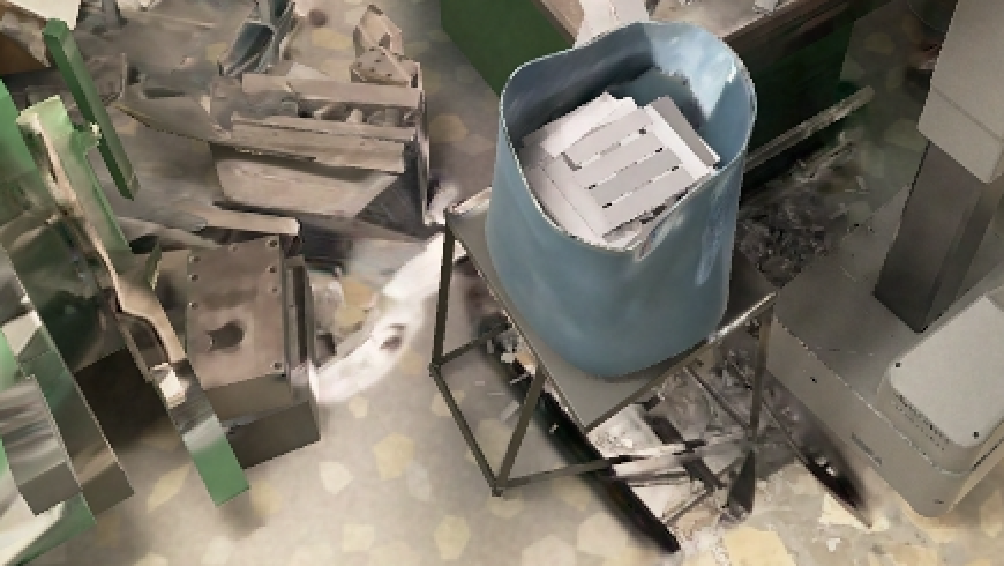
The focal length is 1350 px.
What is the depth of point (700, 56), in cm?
211.8
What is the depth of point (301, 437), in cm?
264.3
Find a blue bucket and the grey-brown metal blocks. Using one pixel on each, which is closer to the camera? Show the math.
Blue bucket: pixel (626, 294), depth: about 193.9 cm
Grey-brown metal blocks: pixel (361, 142), depth: about 277.6 cm
Depths: 193.9 < 277.6
Answer: blue bucket
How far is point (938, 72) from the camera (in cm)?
213.2
